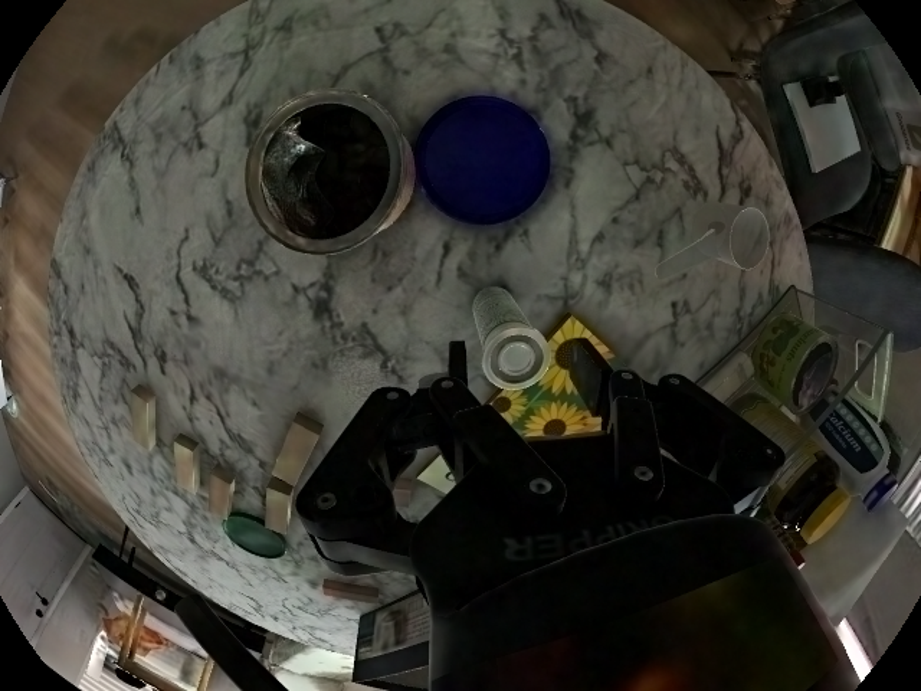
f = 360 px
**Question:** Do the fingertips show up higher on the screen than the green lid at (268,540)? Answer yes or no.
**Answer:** yes

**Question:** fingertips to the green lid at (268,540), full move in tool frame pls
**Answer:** 256 mm left, then 283 mm down, then 72 mm forward

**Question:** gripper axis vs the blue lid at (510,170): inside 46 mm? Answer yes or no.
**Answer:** no

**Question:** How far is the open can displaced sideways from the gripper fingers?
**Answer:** 99 mm left

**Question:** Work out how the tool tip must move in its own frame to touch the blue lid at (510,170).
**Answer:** 7 mm right, then 89 mm up, then 82 mm forward

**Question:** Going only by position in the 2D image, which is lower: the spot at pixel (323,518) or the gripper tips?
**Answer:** the spot at pixel (323,518)

